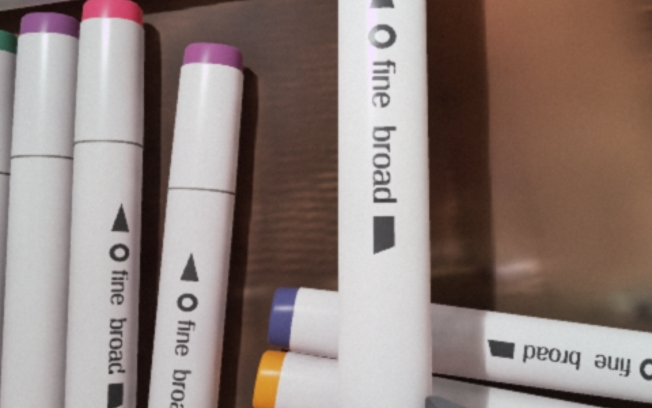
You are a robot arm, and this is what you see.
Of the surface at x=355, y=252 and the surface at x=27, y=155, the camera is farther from the surface at x=27, y=155.
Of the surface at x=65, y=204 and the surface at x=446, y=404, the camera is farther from the surface at x=65, y=204.
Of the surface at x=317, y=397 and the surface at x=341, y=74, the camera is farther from the surface at x=317, y=397.
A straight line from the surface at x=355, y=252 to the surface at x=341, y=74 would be 3 centimetres long.
